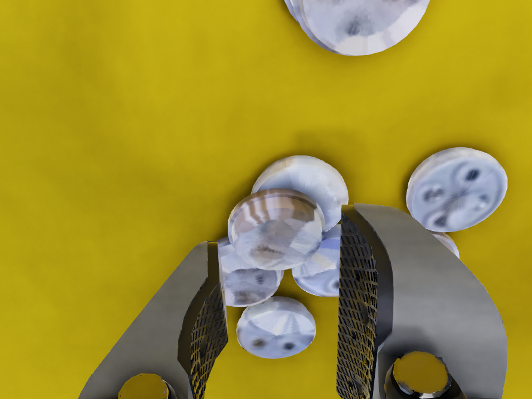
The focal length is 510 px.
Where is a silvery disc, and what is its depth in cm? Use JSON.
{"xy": [260, 241], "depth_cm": 13.3}
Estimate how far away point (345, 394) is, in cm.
12.5
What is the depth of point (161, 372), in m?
0.09
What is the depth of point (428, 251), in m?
0.09
